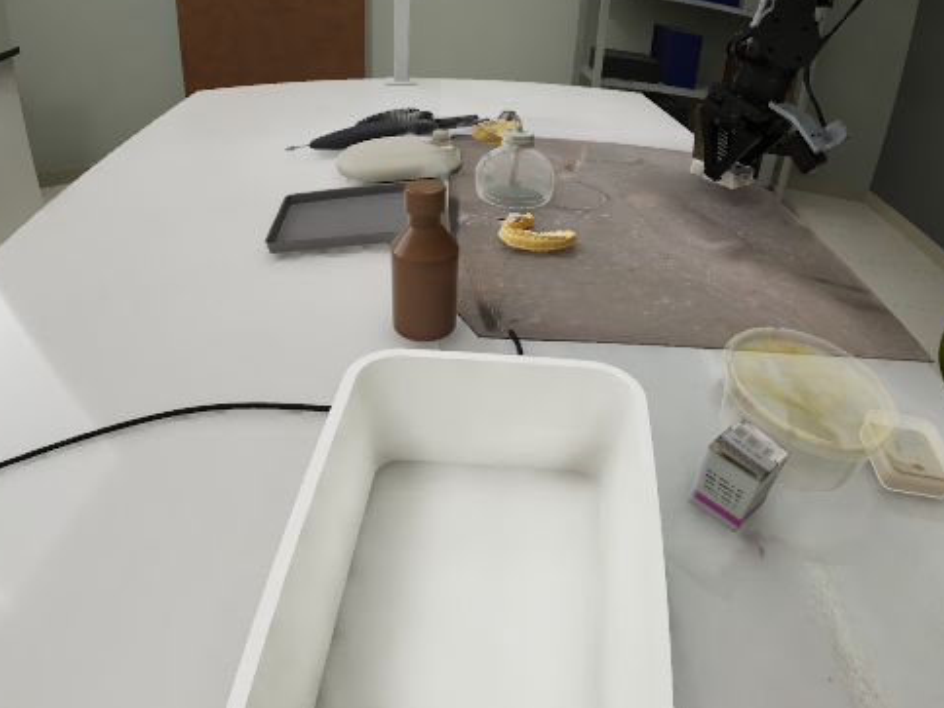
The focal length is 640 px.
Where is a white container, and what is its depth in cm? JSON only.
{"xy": [474, 638], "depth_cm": 23.5}
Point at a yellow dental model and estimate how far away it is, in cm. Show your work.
Pixel: (513, 219)
Edge pixels: (503, 222), (561, 247)
Size in pixels = sqrt((561 - 503)^2 + (247 - 222)^2) = 63 px
Real size ≈ 4.9 cm
Depth = focal length * real size / size in pixels = 640 * 4.9 / 63 = 49.8 cm
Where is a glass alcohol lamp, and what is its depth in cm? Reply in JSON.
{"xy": [504, 186], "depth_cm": 52.2}
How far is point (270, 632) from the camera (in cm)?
16.9
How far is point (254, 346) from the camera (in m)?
0.374
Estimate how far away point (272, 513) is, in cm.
27.8
